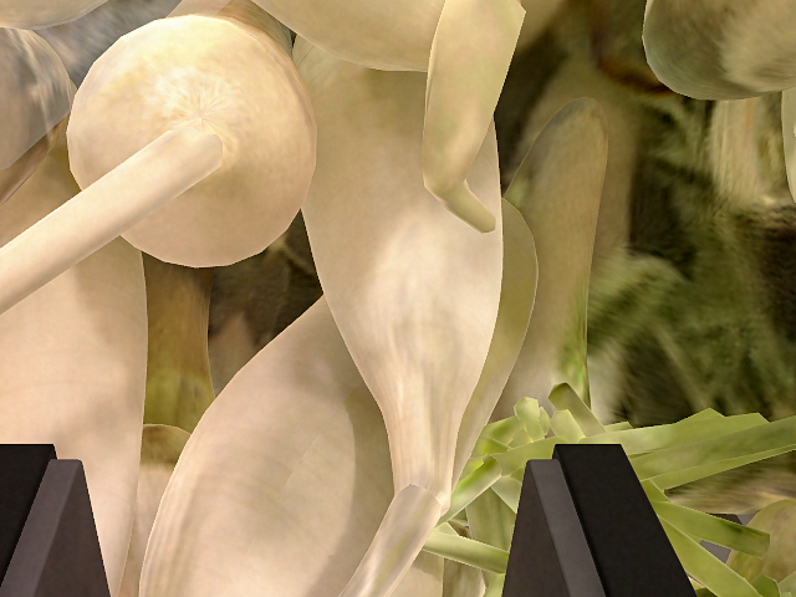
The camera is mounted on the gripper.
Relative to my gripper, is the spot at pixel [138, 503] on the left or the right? left
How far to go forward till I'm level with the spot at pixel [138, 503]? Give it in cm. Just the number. 7.7
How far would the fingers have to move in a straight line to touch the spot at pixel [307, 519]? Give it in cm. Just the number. 6.8
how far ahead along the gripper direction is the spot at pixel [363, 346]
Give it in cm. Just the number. 6.3
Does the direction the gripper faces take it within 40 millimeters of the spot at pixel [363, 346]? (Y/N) Y.
